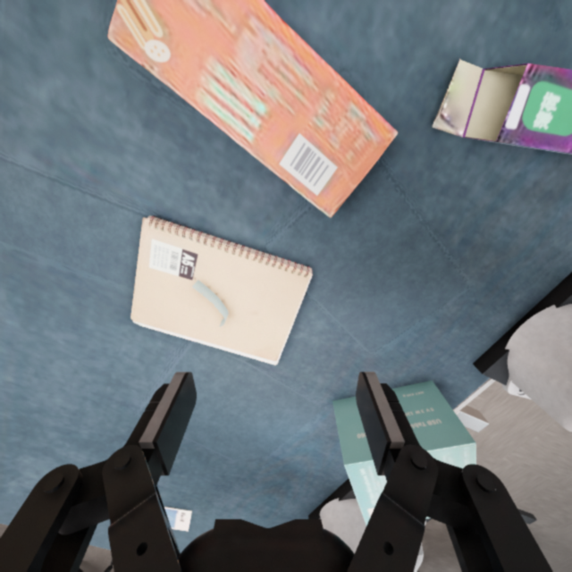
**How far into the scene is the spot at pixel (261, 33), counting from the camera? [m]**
0.190 meters or so.

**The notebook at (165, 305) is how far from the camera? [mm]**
Looks like 334 millimeters.

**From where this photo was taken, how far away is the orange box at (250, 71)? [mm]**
The depth is 199 millimeters.

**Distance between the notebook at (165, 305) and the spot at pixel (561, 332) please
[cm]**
I get 48.8 centimeters.

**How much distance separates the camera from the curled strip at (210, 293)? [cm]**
Approximately 31.7 centimeters.

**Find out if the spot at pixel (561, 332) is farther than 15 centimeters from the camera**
Yes

